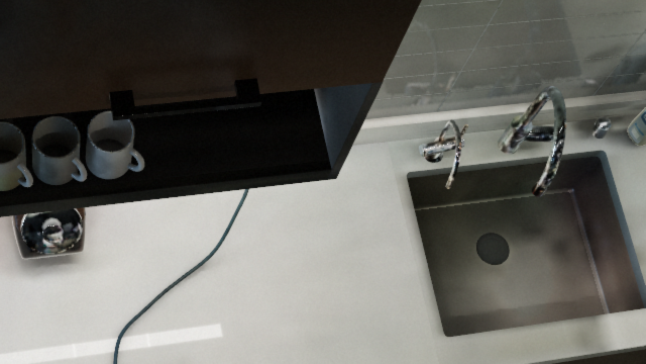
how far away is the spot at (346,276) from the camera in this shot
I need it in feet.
10.2
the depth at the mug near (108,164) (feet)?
7.6
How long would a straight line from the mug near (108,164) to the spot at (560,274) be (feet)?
5.0
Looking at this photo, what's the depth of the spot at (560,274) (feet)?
11.3
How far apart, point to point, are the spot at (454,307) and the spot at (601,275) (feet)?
1.3
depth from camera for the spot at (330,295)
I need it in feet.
10.1
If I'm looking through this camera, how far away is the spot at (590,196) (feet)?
11.4
